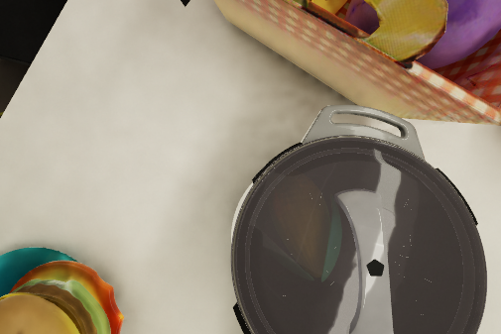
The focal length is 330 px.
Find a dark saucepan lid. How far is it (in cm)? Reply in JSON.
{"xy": [306, 239], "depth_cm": 13.9}
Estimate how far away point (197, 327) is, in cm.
21.8
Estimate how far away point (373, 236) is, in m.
0.132
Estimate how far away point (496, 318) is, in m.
0.219
